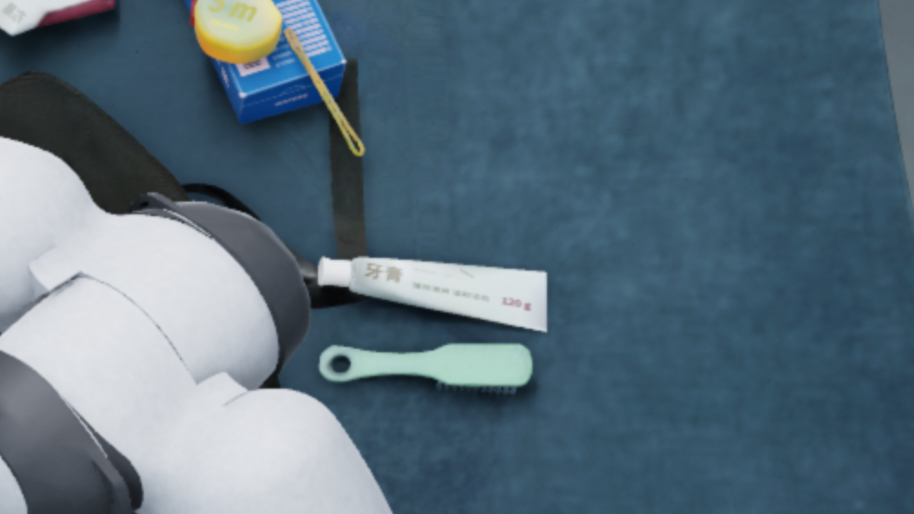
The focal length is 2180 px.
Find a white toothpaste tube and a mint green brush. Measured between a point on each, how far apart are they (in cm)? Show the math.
White toothpaste tube: pixel (409, 276), depth ≈ 173.5 cm
Mint green brush: pixel (446, 367), depth ≈ 170.6 cm
Offset in the image plane ≈ 7.5 cm
Depth offset = 173.5 - 170.6 = 2.9 cm
Distance = √(offset in the image plane² + depth offset²) = √(7.5² + 2.9²) = 8.0 cm
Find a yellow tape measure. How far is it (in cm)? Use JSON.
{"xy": [226, 9], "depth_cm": 176.7}
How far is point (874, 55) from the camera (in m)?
1.906
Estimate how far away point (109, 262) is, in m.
1.140
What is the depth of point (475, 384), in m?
1.699
